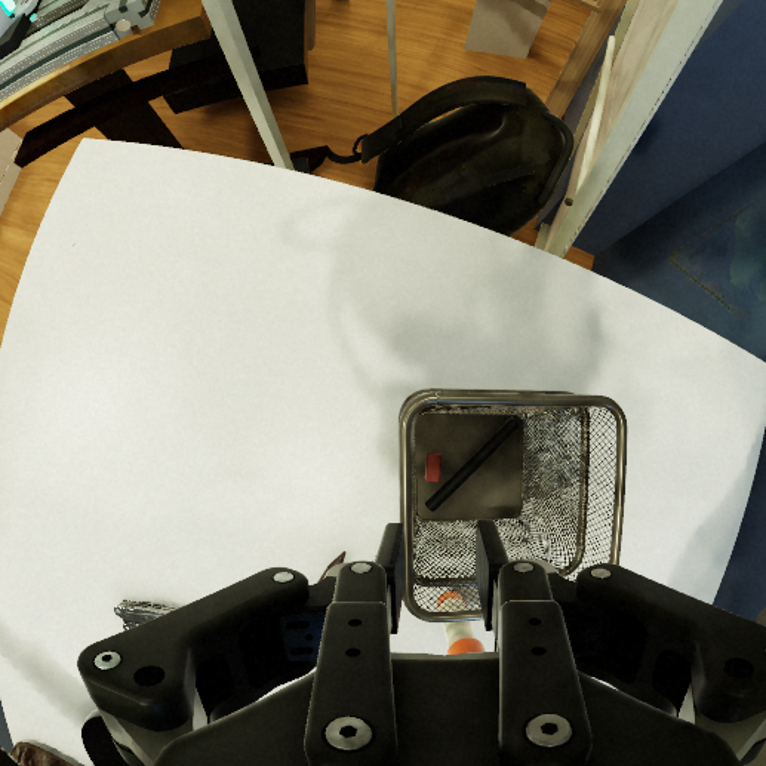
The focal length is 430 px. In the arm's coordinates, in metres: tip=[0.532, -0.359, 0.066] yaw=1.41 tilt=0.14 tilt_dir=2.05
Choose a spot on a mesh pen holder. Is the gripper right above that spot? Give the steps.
Mesh pen holder: pixel (460, 417)
Going straight down, the gripper lands at: (416, 479)
Gap right in the picture ≈ 0.028 m
Gap up in the picture ≈ 0.040 m
Picture right, in the arm's axes = (cos(yaw), sin(yaw)) = (cos(1.41), sin(1.41)) = (0.160, 0.987)
Picture up, in the arm's axes = (-sin(yaw), cos(yaw)) = (-0.987, 0.160)
Move = gap right × picture right + gap up × picture up = 0.028 × (0.160, 0.987) + 0.040 × (-0.987, 0.160) = (-0.035, 0.034) m
New position = tip + move = (0.532, -0.359) + (-0.035, 0.034) = (0.497, -0.325) m
Length of the move = √((-0.035)² + 0.034²) = 0.049 m
Lined up (within 0.02 m)? 0.049 ≥ 0.02, so no
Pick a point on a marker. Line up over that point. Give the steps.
Marker: pixel (508, 430)
Going straight down, the gripper lands at: (416, 479)
Gap right in the picture ≈ 0.058 m
Gap up in the picture ≈ 0.032 m
Picture right, in the arm's axes = (cos(yaw), sin(yaw)) = (cos(1.41), sin(1.41)) = (0.160, 0.987)
Picture up, in the arm's axes = (-sin(yaw), cos(yaw)) = (-0.987, 0.160)
Move = gap right × picture right + gap up × picture up = 0.058 × (0.160, 0.987) + 0.032 × (-0.987, 0.160) = (-0.022, 0.062) m
New position = tip + move = (0.532, -0.359) + (-0.022, 0.062) = (0.510, -0.297) m
Length of the move = √((-0.022)² + 0.062²) = 0.066 m
Lined up before the move (within 0.02 m)? 0.066 ≥ 0.02, so no
